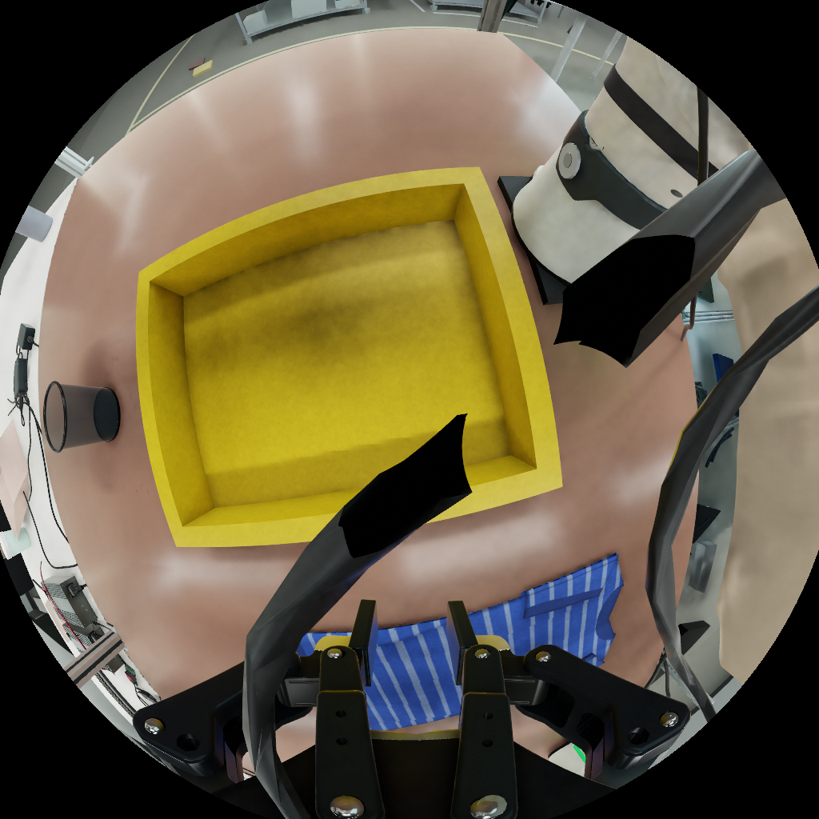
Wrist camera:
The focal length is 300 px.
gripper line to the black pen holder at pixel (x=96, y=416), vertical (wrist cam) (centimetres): up: 10
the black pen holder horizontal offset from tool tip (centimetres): left: 40
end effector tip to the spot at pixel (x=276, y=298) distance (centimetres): 30
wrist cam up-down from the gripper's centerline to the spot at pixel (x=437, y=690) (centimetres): down: 29
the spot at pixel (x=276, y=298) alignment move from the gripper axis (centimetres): left: 14, up: 22
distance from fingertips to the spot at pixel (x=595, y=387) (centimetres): 29
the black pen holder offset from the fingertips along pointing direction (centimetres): 11
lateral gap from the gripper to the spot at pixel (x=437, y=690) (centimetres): right: 4
